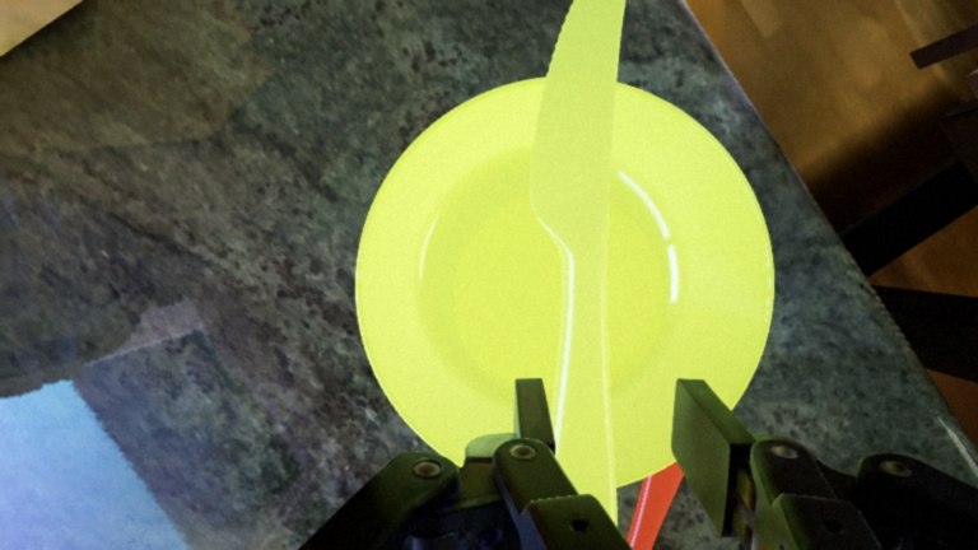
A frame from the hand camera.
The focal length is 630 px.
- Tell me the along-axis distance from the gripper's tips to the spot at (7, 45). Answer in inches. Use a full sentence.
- Along the tool axis, the spot at (7, 45) sits beyond the tool tip by 6.3 in.
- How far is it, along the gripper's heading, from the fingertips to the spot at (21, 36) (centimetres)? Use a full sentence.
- The forward distance from the fingertips along the gripper's axis to the spot at (21, 36) is 16.1 cm.
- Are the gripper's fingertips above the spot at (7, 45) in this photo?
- No.
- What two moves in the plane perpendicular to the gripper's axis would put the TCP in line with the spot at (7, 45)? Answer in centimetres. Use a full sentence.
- The alignment correction needed for the spot at (7, 45) in gripper coordinates is 25.6 cm left and 11.0 cm up.
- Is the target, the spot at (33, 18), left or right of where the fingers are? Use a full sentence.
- The lateral correction needed for the spot at (33, 18) is to the left.
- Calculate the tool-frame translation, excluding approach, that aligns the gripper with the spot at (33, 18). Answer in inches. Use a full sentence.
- In the end effector's frame, pointing the fingers straight at the spot at (33, 18) calls for a shift of 9.4 in left and 4.8 in up.
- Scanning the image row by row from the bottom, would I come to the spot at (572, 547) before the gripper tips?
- Yes.
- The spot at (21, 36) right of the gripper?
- no
